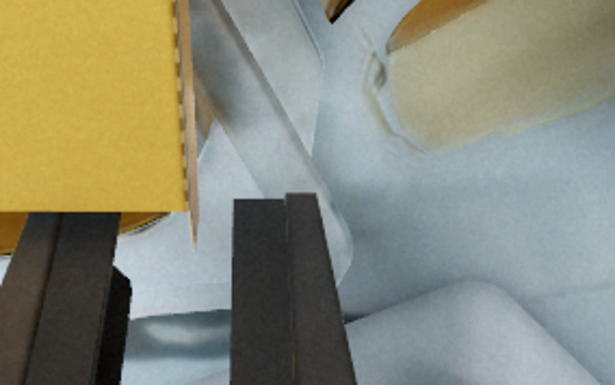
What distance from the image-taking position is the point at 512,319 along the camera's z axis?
372mm

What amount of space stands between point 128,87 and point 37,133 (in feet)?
0.046

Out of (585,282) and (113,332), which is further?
(585,282)

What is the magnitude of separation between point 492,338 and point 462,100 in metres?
0.117

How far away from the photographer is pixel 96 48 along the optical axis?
9.2 centimetres

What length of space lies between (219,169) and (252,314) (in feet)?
0.690

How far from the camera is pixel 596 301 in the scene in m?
0.374

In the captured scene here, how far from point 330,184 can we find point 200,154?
0.063 m

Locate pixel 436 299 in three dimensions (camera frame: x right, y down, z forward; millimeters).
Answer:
(57, 47, 384)

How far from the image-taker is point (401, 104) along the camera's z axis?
285mm

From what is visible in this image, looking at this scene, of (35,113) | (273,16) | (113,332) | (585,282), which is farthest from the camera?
(585,282)

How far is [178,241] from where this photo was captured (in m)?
0.296

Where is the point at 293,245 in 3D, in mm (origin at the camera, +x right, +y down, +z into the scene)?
(-2, 7, 113)

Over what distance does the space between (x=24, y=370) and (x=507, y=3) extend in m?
0.190

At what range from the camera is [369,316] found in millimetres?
413

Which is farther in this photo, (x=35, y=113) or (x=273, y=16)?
(x=273, y=16)

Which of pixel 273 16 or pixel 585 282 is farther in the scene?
pixel 585 282

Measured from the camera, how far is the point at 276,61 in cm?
26.8

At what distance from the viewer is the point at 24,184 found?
0.107m

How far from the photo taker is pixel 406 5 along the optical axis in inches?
11.39

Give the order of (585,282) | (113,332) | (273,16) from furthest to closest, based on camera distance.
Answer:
(585,282) > (273,16) > (113,332)

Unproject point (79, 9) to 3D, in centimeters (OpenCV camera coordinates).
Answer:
(-2.5, -2.0, 8.8)
